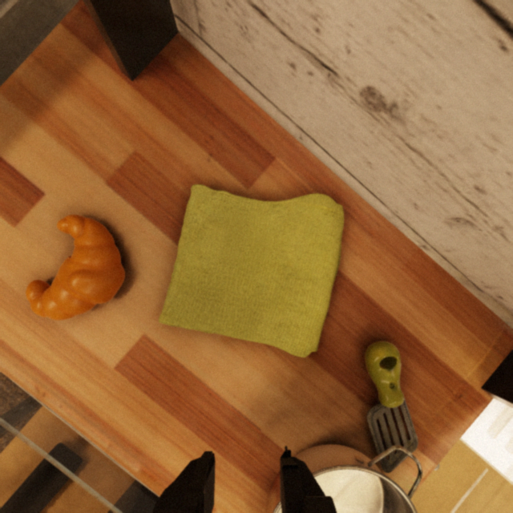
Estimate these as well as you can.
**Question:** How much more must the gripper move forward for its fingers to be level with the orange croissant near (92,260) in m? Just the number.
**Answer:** 0.024

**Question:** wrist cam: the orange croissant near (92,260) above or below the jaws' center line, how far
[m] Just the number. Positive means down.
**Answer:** -0.103

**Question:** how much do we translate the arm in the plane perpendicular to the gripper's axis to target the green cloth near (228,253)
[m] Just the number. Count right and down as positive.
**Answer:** [-0.014, -0.107]

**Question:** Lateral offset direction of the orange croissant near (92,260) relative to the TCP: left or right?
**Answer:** left

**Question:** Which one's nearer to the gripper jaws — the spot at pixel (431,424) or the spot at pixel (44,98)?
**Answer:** spot at pixel (431,424)

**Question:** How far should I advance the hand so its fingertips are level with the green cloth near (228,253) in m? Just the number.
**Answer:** 0.038

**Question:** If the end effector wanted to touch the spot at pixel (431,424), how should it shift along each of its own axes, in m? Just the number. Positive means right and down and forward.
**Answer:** [0.129, 0.015, 0.060]

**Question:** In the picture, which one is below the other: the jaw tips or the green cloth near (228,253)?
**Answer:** the jaw tips

